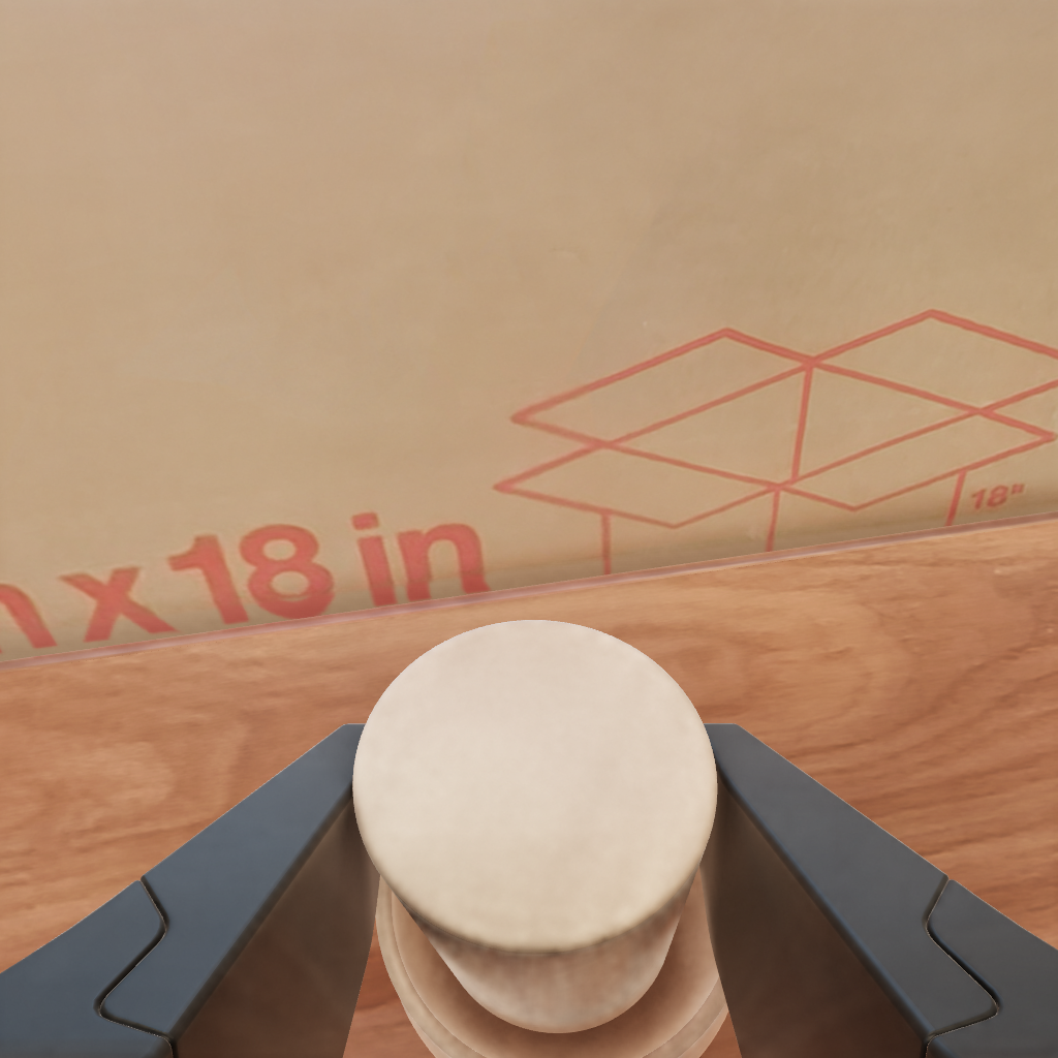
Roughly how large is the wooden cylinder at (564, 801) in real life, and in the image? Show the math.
Physical span: about 3.0 cm
Opposite edges: (411, 916), (694, 706)
Span in pixels = sqrt((694 - 411)^2 + (916 - 706)^2) = 352 px
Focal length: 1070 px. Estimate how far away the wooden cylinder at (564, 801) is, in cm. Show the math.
Distance = focal length * physical span / span in pixels = 1070 * 3.0 / 352 = 9.1 cm
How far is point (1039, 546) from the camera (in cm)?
28.8
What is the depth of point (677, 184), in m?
0.23
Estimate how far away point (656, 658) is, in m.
0.28
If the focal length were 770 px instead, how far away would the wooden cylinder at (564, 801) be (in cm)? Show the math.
Distance = focal length * physical span / span in pixels = 770 * 3.0 / 352 = 6.6 cm
